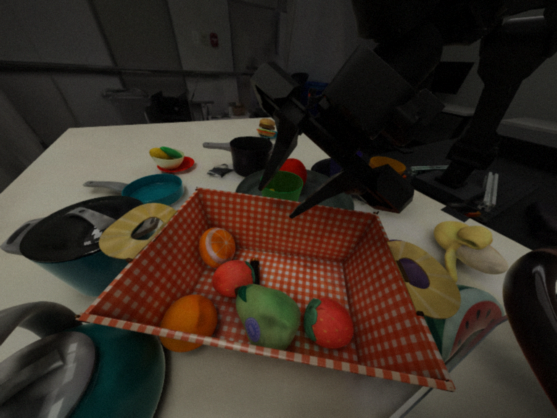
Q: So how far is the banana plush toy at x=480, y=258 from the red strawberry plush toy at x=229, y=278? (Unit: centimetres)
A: approximately 36.2 cm
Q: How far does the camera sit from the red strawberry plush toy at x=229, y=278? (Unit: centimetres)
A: approximately 21.2 cm
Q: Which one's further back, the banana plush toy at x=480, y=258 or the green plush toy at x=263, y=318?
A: the banana plush toy
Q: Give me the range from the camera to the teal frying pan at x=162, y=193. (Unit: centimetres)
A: approximately 41.1 cm
